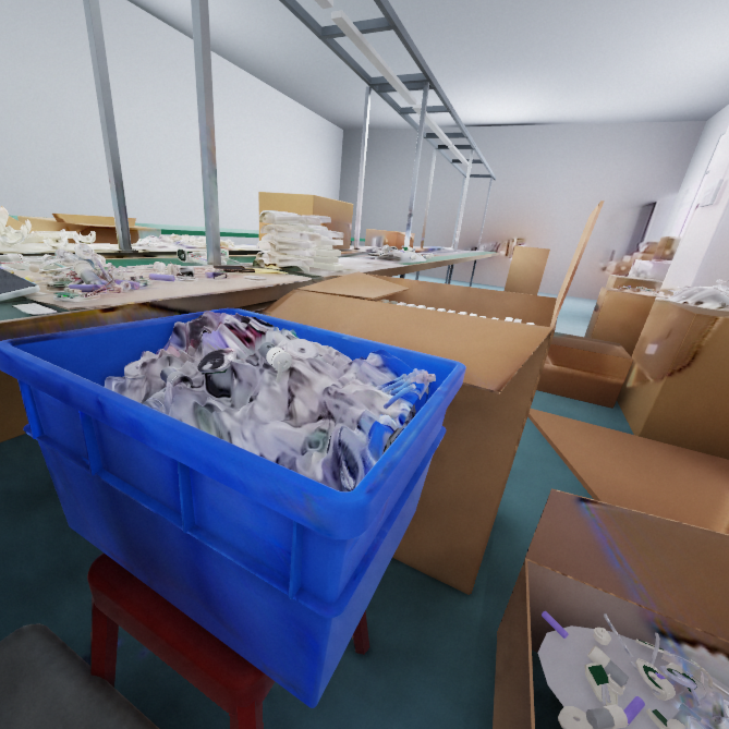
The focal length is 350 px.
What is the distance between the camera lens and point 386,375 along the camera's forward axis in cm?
49.6

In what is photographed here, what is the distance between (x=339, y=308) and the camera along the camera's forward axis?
32.74 inches

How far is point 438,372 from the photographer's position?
59.5cm

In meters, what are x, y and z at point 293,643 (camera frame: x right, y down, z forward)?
(-0.070, 0.277, 0.335)

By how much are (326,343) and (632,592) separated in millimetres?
801

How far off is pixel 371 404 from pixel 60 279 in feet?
1.976

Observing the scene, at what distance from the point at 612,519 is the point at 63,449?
37.35 inches

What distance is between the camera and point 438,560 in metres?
0.979

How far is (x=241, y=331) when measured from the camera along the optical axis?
60.2 centimetres

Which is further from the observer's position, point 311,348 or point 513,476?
point 513,476

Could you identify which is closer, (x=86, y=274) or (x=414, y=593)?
(x=86, y=274)

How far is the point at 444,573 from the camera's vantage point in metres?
0.983

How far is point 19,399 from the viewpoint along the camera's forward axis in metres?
1.373

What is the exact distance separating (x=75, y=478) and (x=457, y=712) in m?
0.859

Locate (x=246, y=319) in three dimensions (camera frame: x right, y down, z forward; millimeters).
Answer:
(-215, -79, 634)

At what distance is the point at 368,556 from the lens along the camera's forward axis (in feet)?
1.115

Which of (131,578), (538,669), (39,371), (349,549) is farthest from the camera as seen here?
(538,669)
